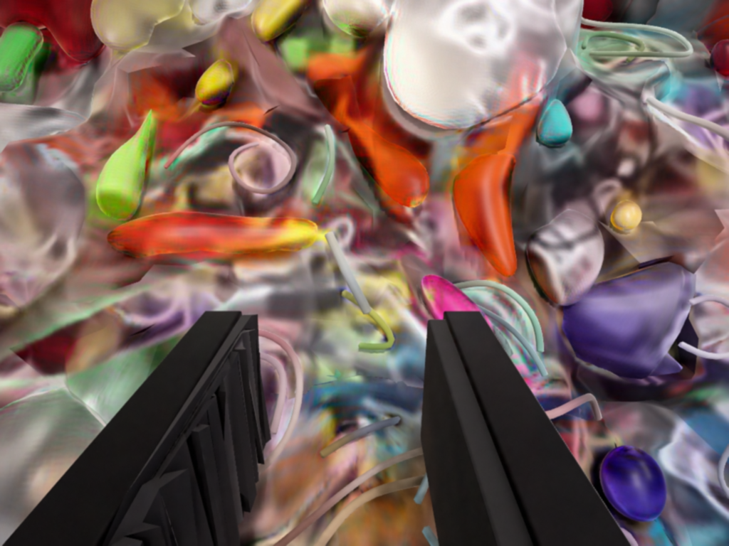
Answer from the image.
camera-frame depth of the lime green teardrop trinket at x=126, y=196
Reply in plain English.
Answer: From where the picture was taken, the lime green teardrop trinket at x=126, y=196 is about 12.7 centimeters away.
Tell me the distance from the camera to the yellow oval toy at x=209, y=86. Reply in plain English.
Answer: The yellow oval toy at x=209, y=86 has a depth from the camera of 15.0 centimeters.
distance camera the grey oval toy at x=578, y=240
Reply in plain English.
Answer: From where the picture was taken, the grey oval toy at x=578, y=240 is about 14.8 centimeters away.
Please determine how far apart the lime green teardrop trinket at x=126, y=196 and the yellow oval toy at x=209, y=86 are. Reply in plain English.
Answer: Going straight from the lime green teardrop trinket at x=126, y=196 to the yellow oval toy at x=209, y=86 covers 5.2 centimeters.
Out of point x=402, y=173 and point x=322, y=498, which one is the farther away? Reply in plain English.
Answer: Checking point x=402, y=173 against point x=322, y=498, the farther from the camera turns out to be point x=402, y=173.
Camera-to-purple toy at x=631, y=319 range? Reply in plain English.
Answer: The purple toy at x=631, y=319 lies at roughly 14.0 centimeters from the camera.
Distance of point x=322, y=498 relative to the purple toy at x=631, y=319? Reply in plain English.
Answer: The purple toy at x=631, y=319 and point x=322, y=498 sit about 11.4 centimeters from each other.
